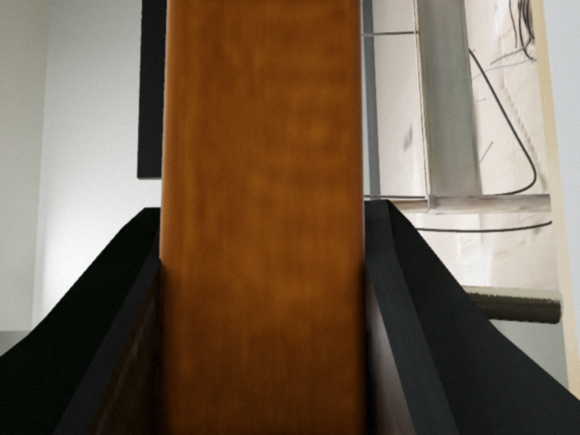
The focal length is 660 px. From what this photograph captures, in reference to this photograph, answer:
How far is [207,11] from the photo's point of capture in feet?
0.230

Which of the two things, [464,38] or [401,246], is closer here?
[401,246]

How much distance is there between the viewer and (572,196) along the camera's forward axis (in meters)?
0.360

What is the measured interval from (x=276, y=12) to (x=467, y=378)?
1.65 inches

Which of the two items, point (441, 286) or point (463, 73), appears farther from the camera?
point (463, 73)

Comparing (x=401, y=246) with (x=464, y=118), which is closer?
(x=401, y=246)

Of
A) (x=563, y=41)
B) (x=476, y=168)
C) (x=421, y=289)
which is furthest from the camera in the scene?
(x=476, y=168)

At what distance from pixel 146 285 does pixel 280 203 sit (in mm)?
16

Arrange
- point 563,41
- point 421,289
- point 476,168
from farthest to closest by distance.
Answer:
1. point 476,168
2. point 563,41
3. point 421,289

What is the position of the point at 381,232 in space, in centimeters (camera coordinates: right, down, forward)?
(1.0, 0.2, 7.2)

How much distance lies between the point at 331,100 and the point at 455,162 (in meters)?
1.670

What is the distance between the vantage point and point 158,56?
173.8 centimetres

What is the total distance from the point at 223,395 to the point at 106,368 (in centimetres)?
1.6

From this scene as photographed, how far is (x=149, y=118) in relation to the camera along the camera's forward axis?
170.5cm

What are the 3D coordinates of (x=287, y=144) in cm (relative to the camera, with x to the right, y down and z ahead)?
(0.0, -0.7, 6.8)

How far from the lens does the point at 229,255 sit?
6.6 centimetres

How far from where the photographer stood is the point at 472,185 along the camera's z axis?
5.477ft

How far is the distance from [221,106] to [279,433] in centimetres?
3.3

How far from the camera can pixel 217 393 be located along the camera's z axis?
65 millimetres

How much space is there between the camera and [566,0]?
1.189 feet

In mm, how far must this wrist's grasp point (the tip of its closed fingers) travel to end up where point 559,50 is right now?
341

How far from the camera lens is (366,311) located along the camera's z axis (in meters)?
0.068

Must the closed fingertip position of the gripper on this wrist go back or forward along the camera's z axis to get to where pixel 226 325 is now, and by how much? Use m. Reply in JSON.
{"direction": "back", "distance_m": 0.022}

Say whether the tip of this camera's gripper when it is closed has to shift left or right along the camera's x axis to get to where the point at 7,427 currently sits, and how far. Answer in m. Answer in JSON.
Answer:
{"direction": "left", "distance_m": 0.018}

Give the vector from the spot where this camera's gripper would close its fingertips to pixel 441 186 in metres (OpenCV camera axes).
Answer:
(0.383, -0.087, 1.581)

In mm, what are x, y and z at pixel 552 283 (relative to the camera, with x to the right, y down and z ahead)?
(736, 185, 1862)
